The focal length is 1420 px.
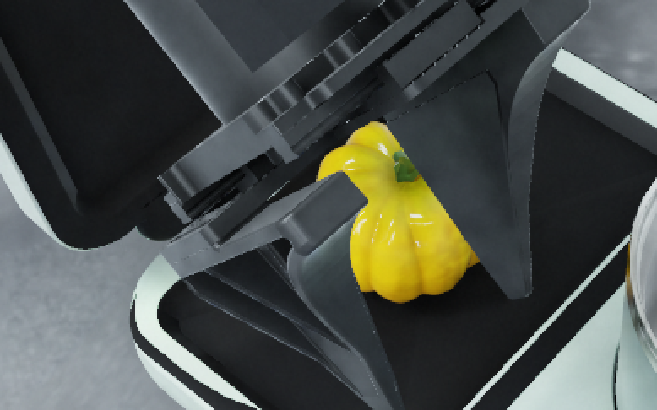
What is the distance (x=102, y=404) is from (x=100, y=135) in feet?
0.471

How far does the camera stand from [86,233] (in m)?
0.611

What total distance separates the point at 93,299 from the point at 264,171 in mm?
323

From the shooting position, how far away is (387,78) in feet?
1.128

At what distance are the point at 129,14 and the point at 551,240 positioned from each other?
0.710ft

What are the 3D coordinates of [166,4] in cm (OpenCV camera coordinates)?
(-4.1, -5.1, 36.5)

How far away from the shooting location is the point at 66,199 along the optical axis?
59.5cm

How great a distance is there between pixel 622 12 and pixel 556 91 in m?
0.118

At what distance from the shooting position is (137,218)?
62.8cm

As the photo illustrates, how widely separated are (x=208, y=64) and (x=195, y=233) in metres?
0.045

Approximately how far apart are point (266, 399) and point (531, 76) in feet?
0.897

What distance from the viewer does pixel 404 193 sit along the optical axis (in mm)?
606

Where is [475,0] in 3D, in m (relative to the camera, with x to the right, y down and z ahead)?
(0.037, -0.052, 0.360)

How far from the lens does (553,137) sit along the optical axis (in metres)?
0.687

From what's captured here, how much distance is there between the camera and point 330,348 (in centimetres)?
41.9

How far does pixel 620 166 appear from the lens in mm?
672

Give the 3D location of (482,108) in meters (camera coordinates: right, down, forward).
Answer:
(0.043, -0.027, 0.397)

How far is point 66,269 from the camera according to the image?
0.725 meters
